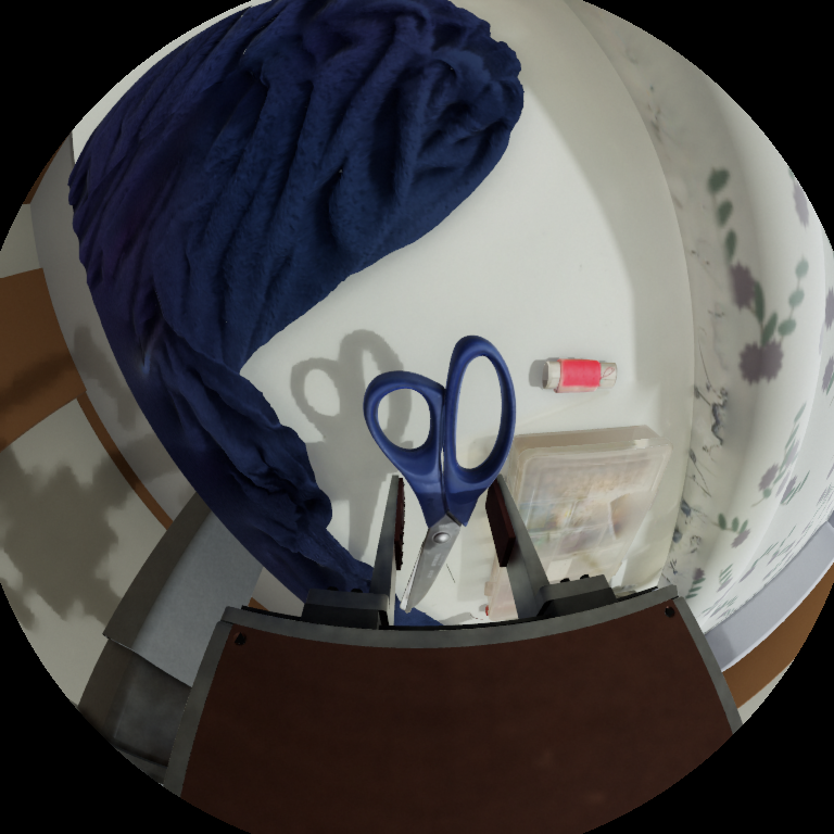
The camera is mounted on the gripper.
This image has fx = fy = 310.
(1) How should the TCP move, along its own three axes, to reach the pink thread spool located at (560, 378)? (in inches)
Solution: Go 2.8 in right, 2.0 in up and 1.5 in forward.
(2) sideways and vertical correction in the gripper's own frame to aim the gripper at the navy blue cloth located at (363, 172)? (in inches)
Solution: Move 1.6 in left and 6.1 in up.
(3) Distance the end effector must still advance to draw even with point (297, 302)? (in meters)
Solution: Point (297, 302) is 0.036 m ahead.
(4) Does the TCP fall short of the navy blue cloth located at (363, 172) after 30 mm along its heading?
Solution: No
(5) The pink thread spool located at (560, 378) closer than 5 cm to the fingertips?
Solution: No
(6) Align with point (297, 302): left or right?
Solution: I'm going with left.
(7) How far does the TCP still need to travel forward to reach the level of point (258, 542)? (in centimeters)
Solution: About 3.8 cm.
